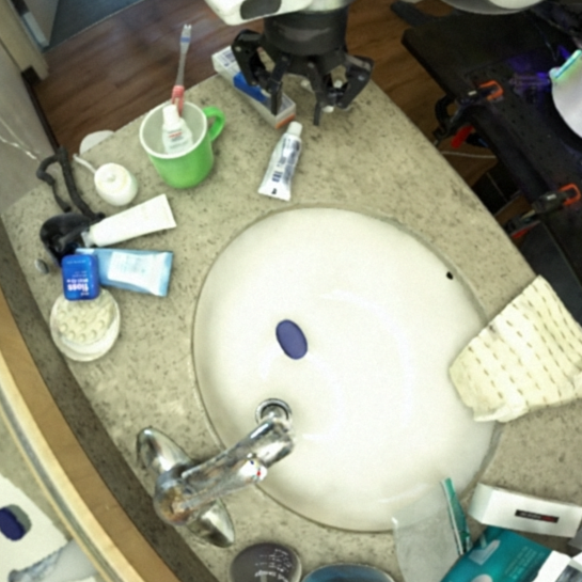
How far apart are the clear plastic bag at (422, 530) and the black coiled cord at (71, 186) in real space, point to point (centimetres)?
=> 59.5 cm
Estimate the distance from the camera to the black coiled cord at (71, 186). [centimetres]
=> 47.5 cm
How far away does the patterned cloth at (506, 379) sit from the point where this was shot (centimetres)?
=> 45.6 cm
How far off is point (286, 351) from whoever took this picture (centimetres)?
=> 54.0 cm
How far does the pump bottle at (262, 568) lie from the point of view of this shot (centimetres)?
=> 36.1 cm
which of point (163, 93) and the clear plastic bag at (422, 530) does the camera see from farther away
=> point (163, 93)
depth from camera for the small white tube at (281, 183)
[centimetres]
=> 49.6 cm
